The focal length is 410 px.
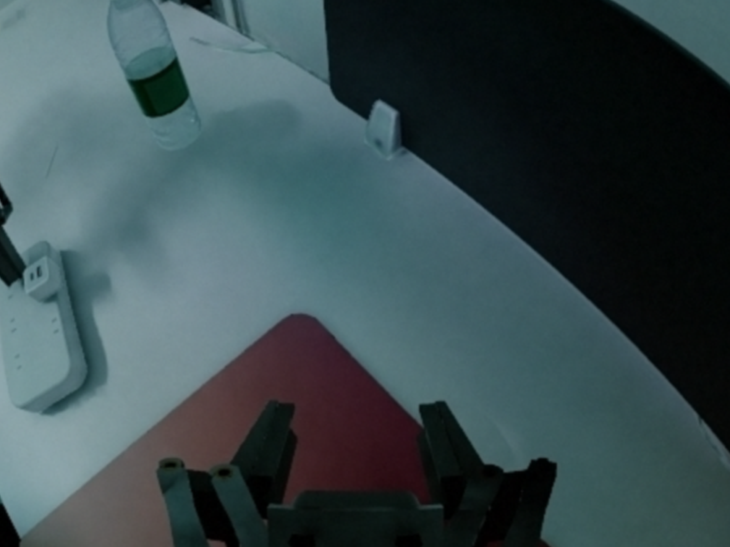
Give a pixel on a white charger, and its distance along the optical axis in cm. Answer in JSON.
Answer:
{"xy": [42, 274], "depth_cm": 30.3}

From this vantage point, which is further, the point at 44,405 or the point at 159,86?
the point at 159,86

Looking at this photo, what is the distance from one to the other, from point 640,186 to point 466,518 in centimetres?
24.6

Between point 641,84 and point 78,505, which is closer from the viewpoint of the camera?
point 641,84

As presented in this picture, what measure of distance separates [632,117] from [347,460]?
31.7 centimetres

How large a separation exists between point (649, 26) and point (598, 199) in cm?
14.0

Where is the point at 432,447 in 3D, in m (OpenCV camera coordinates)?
(0.026, 0.065, 0.142)

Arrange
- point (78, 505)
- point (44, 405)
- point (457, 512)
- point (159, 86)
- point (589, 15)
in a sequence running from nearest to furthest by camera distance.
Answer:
point (457, 512) → point (589, 15) → point (78, 505) → point (44, 405) → point (159, 86)

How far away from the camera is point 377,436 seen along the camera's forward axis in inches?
12.01

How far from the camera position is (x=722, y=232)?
0.634 ft

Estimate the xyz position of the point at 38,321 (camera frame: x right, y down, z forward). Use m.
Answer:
(-0.318, 0.047, 0.307)

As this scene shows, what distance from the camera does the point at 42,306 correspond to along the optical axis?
1.029ft

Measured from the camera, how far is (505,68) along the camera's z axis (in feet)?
0.845

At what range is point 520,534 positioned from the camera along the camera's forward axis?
0.283 feet

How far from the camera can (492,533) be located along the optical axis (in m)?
0.114

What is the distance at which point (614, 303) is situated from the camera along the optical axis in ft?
1.060

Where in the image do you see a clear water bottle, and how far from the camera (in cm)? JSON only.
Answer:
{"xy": [161, 73], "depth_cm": 34.0}

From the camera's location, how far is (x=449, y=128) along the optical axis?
0.351 metres

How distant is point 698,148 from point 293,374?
1.102 feet
